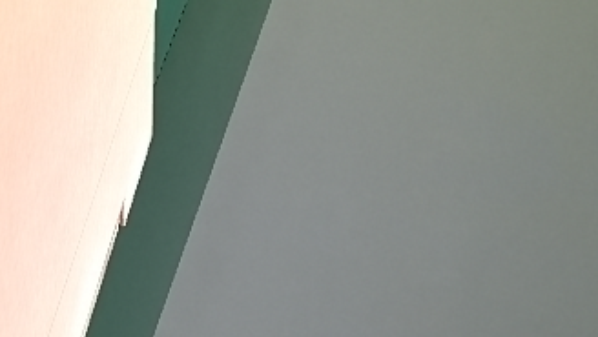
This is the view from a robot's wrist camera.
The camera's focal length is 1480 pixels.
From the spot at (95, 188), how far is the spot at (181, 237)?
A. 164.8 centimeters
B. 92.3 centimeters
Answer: B.
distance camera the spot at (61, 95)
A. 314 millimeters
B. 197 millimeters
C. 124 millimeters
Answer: A.
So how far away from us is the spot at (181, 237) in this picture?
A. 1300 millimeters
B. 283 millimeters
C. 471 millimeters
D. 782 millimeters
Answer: A.
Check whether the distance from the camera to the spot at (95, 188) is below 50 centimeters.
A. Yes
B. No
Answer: A.
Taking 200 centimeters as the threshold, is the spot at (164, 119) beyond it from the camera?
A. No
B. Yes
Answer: A.
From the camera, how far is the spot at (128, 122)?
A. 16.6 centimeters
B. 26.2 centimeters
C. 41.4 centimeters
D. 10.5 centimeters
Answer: C.
